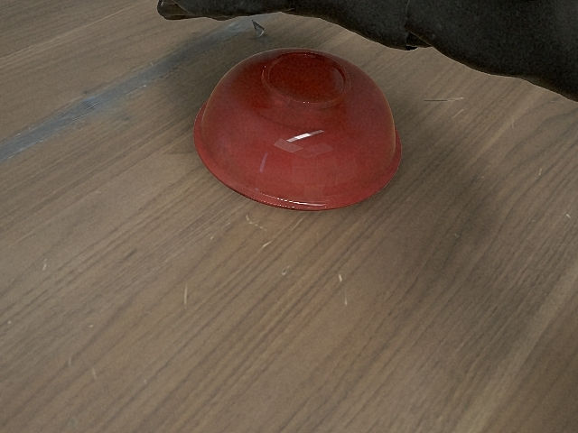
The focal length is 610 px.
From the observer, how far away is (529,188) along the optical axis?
1.515 feet

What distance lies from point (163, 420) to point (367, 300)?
0.140 metres

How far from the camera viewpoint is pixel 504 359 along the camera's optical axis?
0.357m

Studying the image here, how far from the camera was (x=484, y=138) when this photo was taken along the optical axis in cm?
49.8

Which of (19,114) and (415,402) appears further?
(19,114)

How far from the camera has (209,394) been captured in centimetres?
32.4

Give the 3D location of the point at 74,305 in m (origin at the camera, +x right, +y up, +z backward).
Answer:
(-0.125, -0.052, -0.352)

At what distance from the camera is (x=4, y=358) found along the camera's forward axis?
1.069 feet

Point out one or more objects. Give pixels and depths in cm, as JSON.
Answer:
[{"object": "red bowl", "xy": [248, 126], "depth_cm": 41.3}]

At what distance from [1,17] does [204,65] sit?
0.633 ft

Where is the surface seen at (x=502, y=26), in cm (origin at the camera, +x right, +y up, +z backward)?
(9.2, 8.1, -26.0)

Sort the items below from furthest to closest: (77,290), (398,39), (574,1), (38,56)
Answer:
(38,56) > (77,290) > (574,1) > (398,39)

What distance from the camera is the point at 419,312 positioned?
373 millimetres

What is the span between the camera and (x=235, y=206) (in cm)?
41.8

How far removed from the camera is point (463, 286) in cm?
39.1

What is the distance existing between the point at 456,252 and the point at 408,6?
199 mm

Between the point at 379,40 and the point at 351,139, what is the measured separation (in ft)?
0.476

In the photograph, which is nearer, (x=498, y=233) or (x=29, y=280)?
(x=29, y=280)
